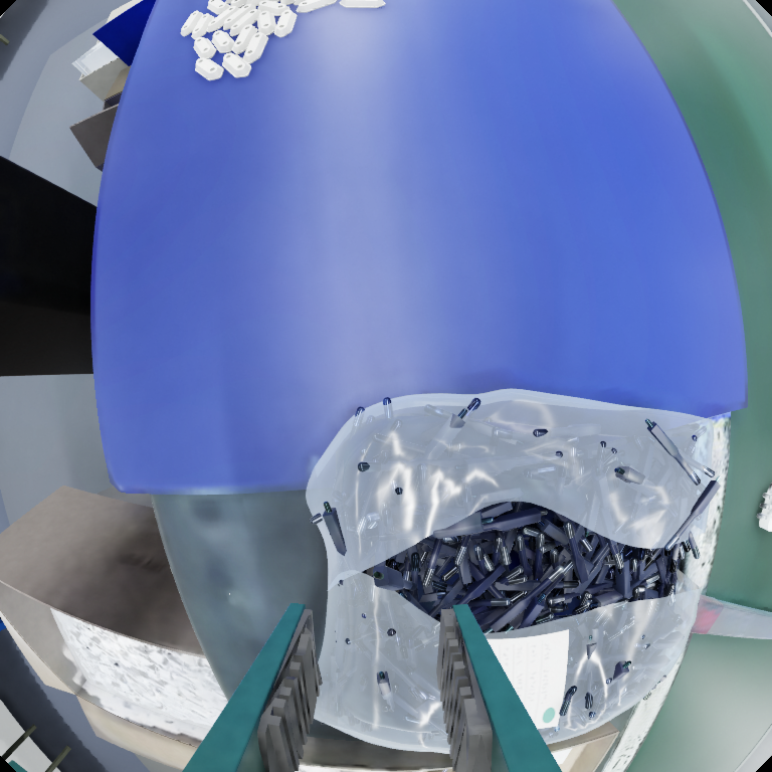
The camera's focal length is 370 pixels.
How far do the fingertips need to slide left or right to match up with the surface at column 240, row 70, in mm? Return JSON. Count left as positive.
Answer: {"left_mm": 91}
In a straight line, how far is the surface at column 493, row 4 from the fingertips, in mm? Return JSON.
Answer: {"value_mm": 369}
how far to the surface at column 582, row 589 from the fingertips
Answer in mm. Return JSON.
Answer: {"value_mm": 127}
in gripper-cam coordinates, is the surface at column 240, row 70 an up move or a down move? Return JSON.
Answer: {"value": "up"}
